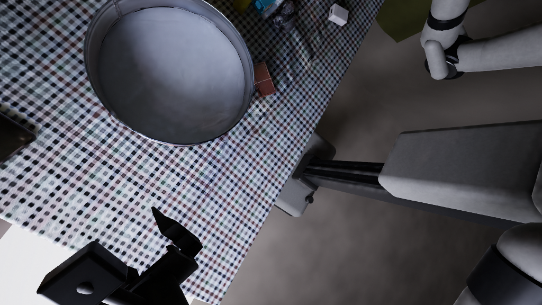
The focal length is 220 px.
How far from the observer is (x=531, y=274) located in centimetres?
22.4

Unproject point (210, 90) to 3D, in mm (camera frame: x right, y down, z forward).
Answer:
(-129, -133, 475)

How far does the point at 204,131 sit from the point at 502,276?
48.7cm

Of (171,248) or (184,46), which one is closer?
(171,248)

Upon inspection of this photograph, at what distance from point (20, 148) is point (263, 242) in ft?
3.859

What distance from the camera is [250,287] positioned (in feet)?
4.261

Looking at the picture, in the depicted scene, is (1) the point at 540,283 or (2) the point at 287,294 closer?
(1) the point at 540,283

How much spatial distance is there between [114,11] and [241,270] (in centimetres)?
128.6

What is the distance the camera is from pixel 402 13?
100.2 cm

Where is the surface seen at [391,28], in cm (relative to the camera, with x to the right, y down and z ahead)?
(59.2, -60.5, 108.9)

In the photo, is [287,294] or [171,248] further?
[287,294]

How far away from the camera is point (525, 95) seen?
43.96 inches

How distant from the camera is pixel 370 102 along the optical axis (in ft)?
5.520

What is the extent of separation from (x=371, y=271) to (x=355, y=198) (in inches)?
23.40

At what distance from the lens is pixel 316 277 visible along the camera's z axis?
148.9cm

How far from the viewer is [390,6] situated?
101.2cm

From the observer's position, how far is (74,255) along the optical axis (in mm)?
181
